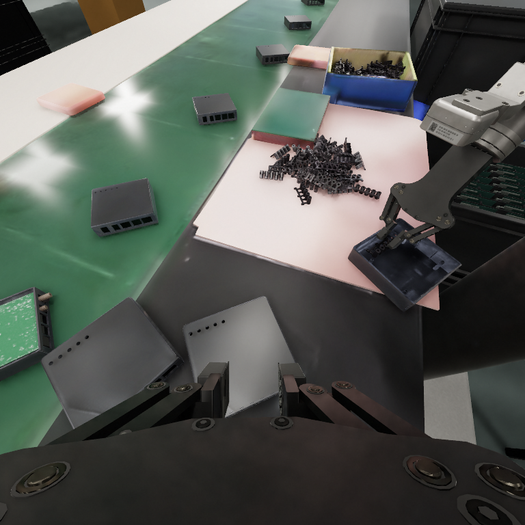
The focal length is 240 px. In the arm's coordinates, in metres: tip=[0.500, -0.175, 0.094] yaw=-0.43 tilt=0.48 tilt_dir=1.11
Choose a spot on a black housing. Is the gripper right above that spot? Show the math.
Black housing: at (400, 278)
Going straight down, the gripper lands at: (256, 400)
Offset right in the picture: about 0.213 m
Offset up in the picture: about 0.158 m
Picture right, in the arm's axes = (cos(yaw), sin(yaw)) = (cos(-0.43), sin(-0.43)) = (0.909, -0.417)
Picture up, in the arm's axes = (-sin(yaw), cos(yaw)) = (0.417, 0.909)
Move = offset right * picture right + offset up * picture up = 0.213 * (0.909, -0.417) + 0.158 * (0.417, 0.909) = (0.260, 0.055) m
Target = tip + move = (0.500, -0.175) + (0.260, 0.055) = (0.760, -0.120) m
Length of the move = sqrt(0.260^2 + 0.055^2) = 0.266 m
Lined up (within 0.02 m)? 0.266 >= 0.02, so no
